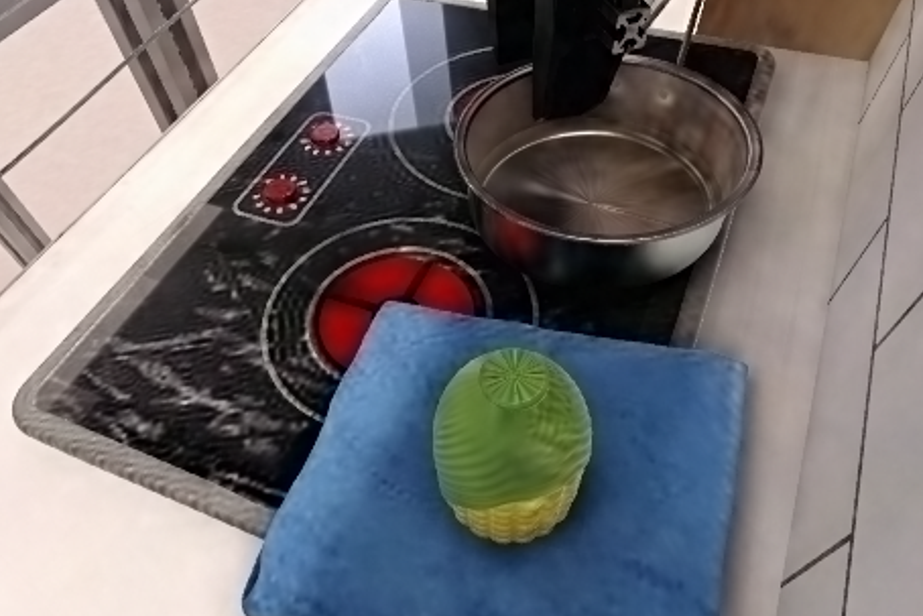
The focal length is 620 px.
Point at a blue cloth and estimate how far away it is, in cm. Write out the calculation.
Pixel: (350, 558)
Opposite edges: (294, 481), (725, 550)
Span in the image = sqrt((725 - 294)^2 + (550 - 481)^2) = 436 px
Physical span: about 11.2 cm
Distance = focal length * physical span / span in the image = 620 * 11.2 / 436 = 15.9 cm
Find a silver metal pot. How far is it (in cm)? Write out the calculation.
Pixel: (617, 188)
Opposite edges: (477, 232), (737, 97)
Span in the image = sqrt((737 - 477)^2 + (232 - 97)^2) = 293 px
Physical span: about 9.7 cm
Distance = focal length * physical span / span in the image = 620 * 9.7 / 293 = 20.5 cm
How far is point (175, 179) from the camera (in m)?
0.254
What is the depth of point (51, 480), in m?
0.183
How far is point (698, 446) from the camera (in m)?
0.166
